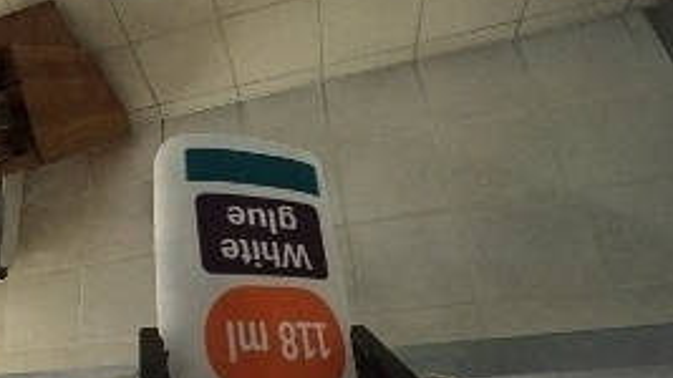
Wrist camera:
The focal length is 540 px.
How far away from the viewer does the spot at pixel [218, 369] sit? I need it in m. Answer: 0.131 meters
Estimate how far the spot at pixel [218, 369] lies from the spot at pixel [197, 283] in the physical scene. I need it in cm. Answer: 2.5 centimeters
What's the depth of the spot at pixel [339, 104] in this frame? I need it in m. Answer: 0.756 meters
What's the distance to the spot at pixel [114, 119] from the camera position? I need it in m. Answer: 0.677 meters
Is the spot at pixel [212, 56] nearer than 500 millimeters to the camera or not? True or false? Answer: False
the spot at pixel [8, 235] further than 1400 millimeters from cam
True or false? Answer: False
